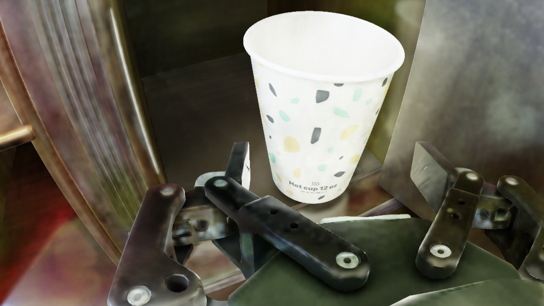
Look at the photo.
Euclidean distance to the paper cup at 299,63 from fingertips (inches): 3.1
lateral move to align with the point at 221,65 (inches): left: 3.7
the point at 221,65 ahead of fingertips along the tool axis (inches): 8.6
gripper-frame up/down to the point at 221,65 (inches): up: 0.3
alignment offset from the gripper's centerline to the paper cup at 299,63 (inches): left: 0.5 / up: 1.4
